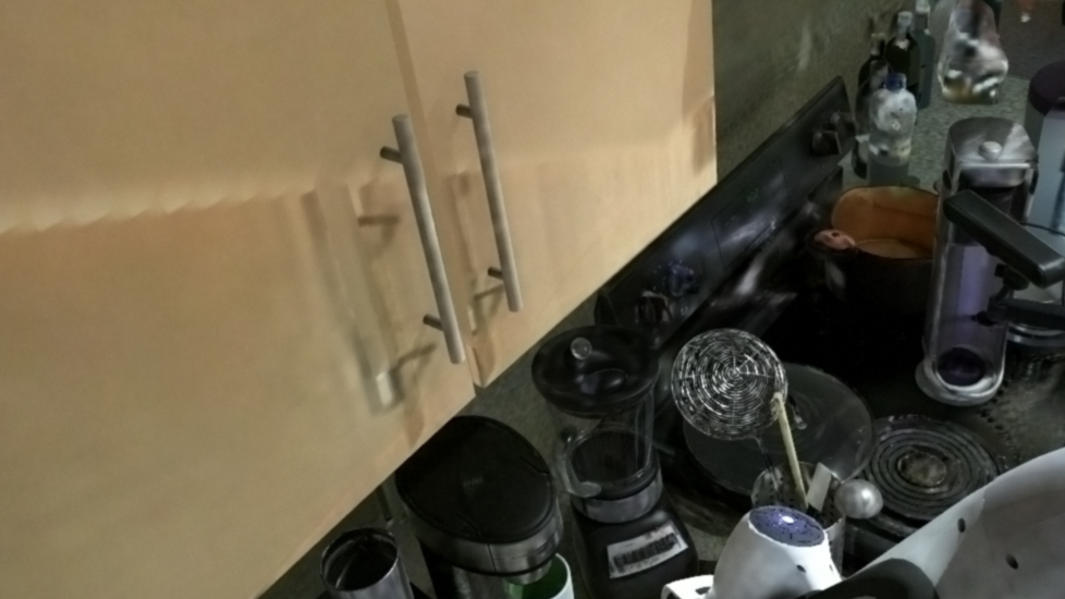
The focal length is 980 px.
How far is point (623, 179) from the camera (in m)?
0.952
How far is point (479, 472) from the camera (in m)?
1.149
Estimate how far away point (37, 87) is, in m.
0.489
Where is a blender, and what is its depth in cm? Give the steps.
Location: (604, 551)
Edge pixels: (577, 559), (684, 525)
Size in pixels = √((684 − 577)² + (559 − 525)²) = 112 px
Actual size ≈ 16.0 cm
Distance from the camera = focal length × actual size ÷ size in pixels = 980 × 16.0 ÷ 112 = 140.0 cm
